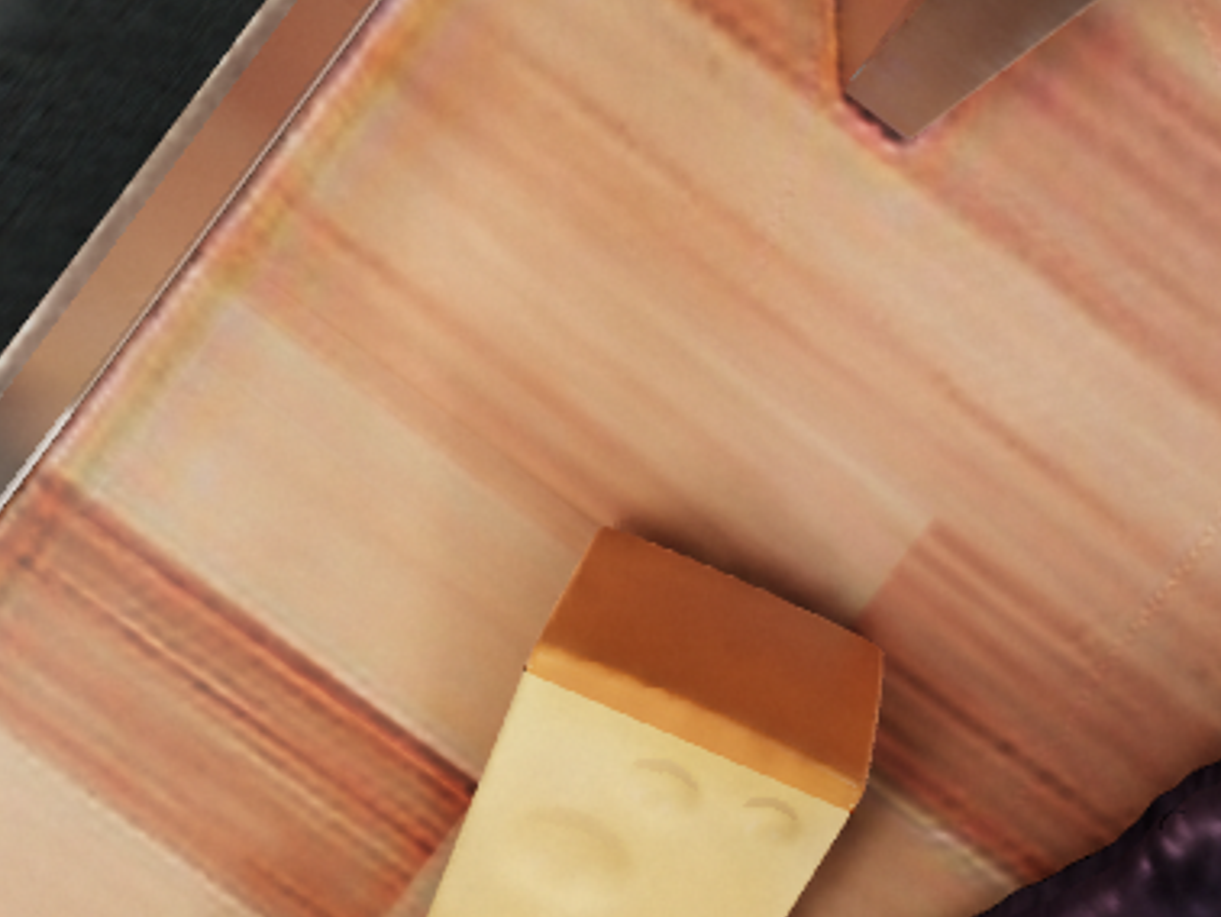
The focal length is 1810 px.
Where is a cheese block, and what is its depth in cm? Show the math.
Location: (634, 866)
Endpoints: (501, 729), (820, 862)
Apparent size = √((820 - 501)² + (862 - 729)²) = 346 px
Real size ≈ 3.8 cm
Depth = focal length × real size / apparent size = 1810 × 3.8 / 346 = 19.9 cm
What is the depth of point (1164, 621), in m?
0.23
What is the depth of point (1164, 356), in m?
0.22
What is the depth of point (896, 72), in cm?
18.3
